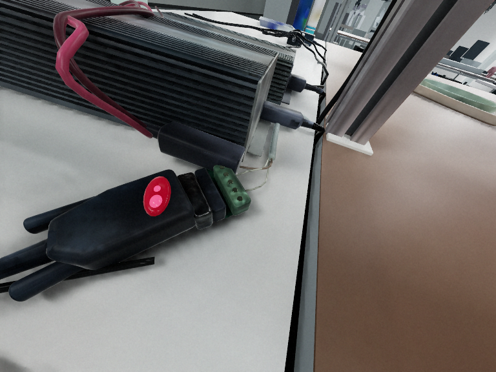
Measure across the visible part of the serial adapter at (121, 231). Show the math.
Actual size ≈ 2.9 cm
Opposite edges: (105, 190), (132, 256)
Apparent size = √((132 − 105)² + (256 − 190)²) = 71 px
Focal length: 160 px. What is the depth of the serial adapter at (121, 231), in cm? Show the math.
Depth = focal length × actual size ÷ apparent size = 160 × 2.9 ÷ 71 = 6.5 cm
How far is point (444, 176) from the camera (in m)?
0.164
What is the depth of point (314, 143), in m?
0.176
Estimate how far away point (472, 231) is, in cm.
11.8
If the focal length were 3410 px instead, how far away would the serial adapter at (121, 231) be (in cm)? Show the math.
Depth = focal length × actual size ÷ apparent size = 3410 × 2.9 ÷ 71 = 139.3 cm
